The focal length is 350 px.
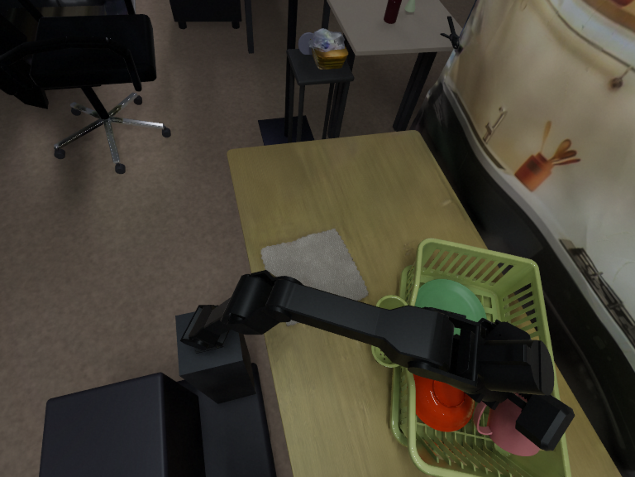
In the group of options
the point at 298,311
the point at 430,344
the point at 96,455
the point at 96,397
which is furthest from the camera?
the point at 96,397

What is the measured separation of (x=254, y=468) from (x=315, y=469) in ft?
2.034

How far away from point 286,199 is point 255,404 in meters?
0.785

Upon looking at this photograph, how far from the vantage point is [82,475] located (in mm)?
764

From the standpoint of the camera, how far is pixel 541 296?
751mm

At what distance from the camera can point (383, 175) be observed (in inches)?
44.68

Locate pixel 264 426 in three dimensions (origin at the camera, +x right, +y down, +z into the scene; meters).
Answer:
(-0.190, 0.680, 1.268)

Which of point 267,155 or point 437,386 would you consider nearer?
point 437,386

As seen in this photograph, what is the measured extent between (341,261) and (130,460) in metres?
0.675

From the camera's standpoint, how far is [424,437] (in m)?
0.714

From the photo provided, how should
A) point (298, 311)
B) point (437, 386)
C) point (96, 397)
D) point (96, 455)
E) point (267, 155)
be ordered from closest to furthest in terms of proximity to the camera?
point (298, 311)
point (437, 386)
point (96, 455)
point (96, 397)
point (267, 155)

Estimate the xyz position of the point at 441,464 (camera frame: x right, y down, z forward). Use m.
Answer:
(0.207, 0.375, 0.584)

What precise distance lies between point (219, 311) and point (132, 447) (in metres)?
0.476

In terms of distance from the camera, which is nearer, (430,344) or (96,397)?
(430,344)

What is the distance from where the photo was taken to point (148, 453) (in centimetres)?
79.6

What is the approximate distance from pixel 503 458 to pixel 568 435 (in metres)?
0.235

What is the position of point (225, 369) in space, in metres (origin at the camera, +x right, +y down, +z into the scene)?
(-0.221, 0.315, 0.842)

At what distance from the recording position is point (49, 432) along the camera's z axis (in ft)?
2.616

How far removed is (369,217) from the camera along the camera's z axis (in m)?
1.044

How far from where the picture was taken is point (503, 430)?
0.533 meters

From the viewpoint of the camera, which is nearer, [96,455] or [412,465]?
[412,465]

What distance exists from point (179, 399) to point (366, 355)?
57.0cm

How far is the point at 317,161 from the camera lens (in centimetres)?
113.8
